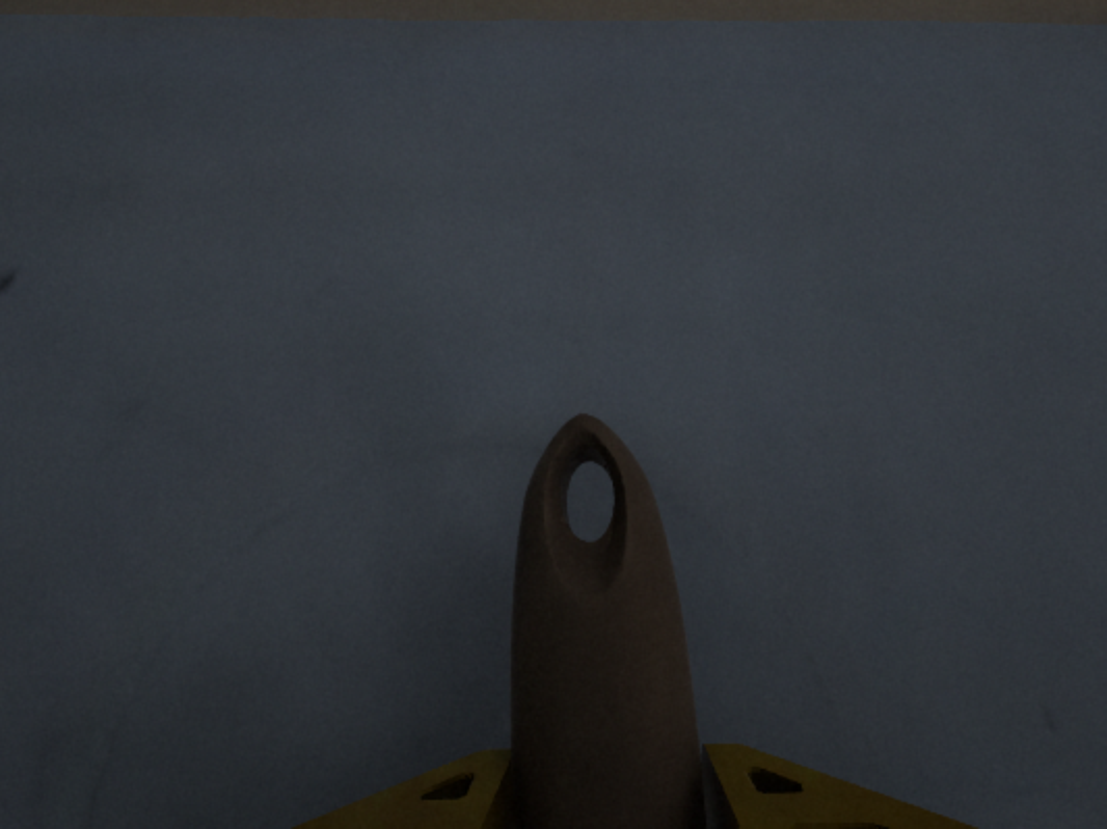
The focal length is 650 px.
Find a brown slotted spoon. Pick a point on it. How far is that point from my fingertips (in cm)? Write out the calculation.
Where the fingertips would meet: pixel (607, 777), depth ≈ 8.8 cm
Brown slotted spoon: pixel (595, 763), depth ≈ 7.5 cm
Forward = object depth - fingertip depth = 7.5 - 8.8 = -1.3 cm
Right of the fingertips ≈ -0.2 cm
Down from the fingertips ≈ -0.9 cm
Total distance = √(forward² + right² + down²) = √((-1.3)² + (-0.2)² + (-0.9)²) = 1.6 cm
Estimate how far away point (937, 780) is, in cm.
13.0
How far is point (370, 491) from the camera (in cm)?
15.0
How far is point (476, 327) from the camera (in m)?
0.164
